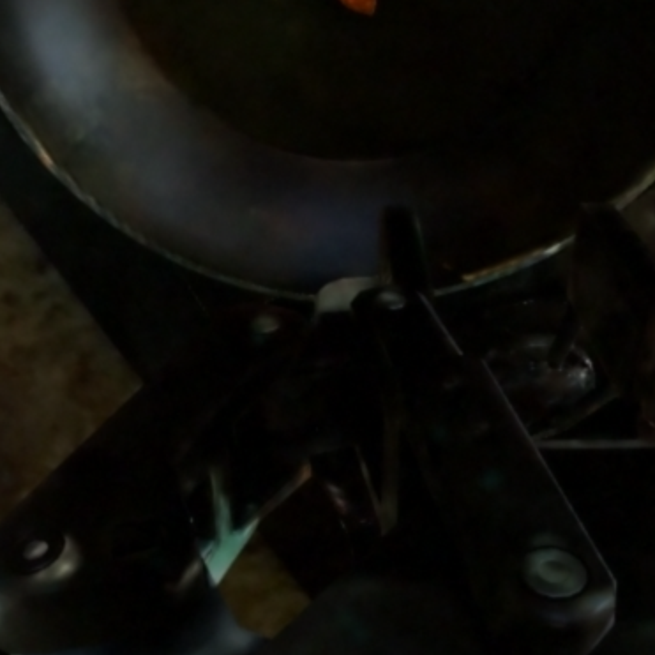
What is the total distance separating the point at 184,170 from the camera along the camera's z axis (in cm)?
26.3

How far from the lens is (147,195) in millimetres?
255

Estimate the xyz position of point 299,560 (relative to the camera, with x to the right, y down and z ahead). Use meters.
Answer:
(-0.017, 0.139, 0.516)

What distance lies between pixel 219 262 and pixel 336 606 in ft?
0.614

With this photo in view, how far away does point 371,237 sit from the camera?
273mm

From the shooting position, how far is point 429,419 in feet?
0.308

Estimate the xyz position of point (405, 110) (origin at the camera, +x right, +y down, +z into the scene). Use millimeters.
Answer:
(24, -68, 265)

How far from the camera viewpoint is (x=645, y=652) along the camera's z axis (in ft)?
0.250

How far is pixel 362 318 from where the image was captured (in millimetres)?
122

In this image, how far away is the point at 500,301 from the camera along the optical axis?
38.7 centimetres

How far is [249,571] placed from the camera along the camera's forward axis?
0.529 m

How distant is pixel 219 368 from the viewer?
111 mm

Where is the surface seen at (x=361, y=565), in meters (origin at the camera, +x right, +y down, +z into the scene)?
(0.003, 0.024, 0.087)
